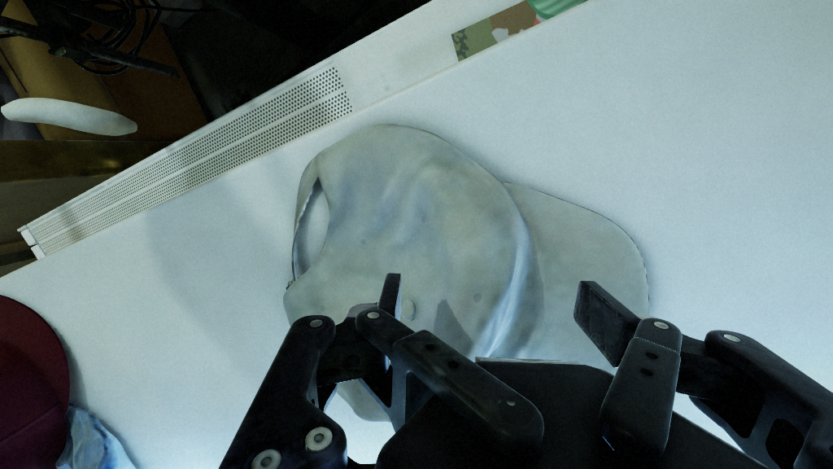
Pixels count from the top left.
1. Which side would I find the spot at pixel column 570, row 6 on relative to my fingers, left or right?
right
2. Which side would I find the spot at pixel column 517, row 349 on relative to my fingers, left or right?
right
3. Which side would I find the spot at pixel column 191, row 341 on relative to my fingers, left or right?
left
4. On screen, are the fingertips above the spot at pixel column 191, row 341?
yes
